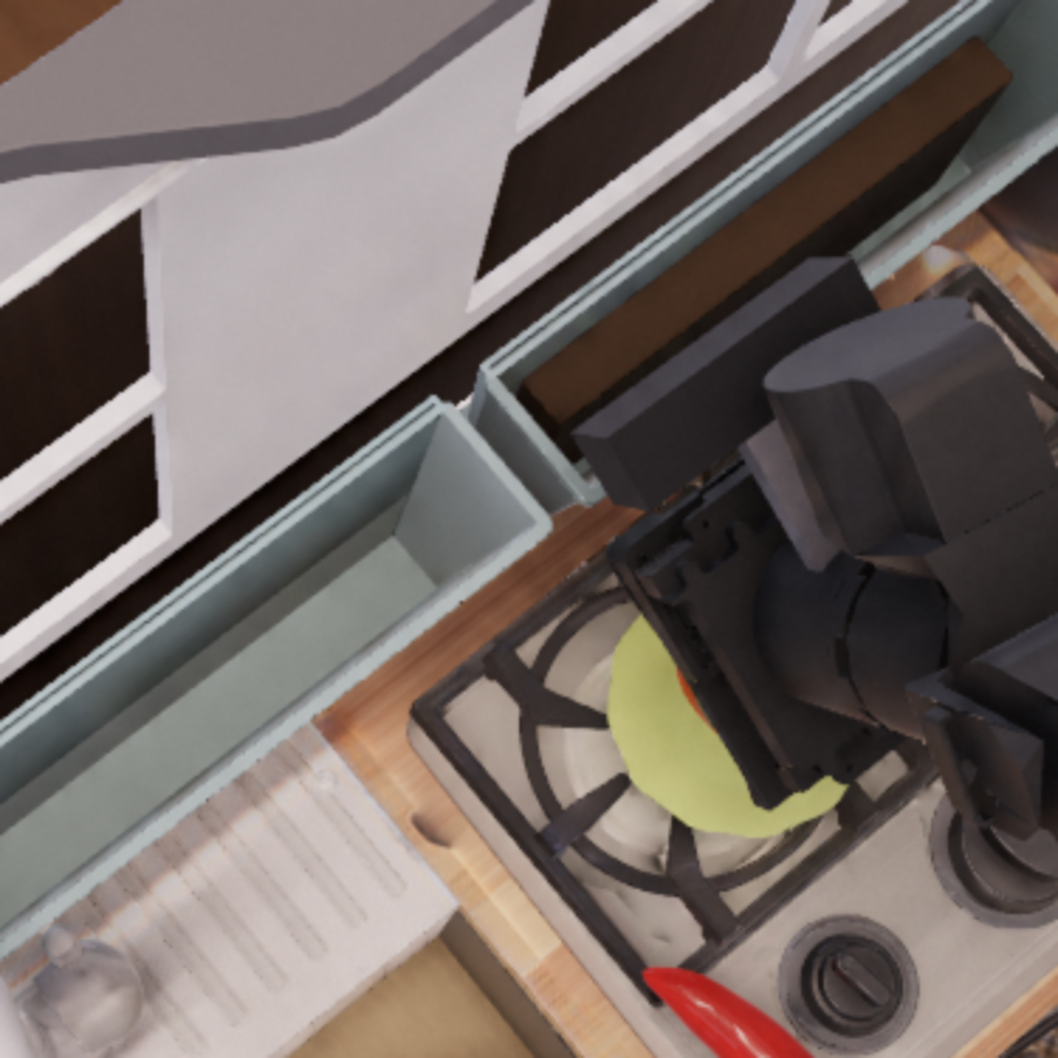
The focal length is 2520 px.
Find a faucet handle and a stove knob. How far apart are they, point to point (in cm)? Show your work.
Faucet handle: pixel (94, 1002), depth: about 82.6 cm
Stove knob: pixel (844, 966), depth: about 86.6 cm
Gap in the image plane: about 25.4 cm
Depth gap = 86.6 - 82.6 = 4.0 cm
Straight-line distance = sqrt(gap in the image plane^2 + depth gap^2) = sqrt(25.4^2 + 4.0^2) = 25.7 cm
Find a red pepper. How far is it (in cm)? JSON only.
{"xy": [765, 1053], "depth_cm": 85.4}
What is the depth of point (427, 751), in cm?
90.5
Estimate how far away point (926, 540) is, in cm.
63.7
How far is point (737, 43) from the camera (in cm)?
126.0
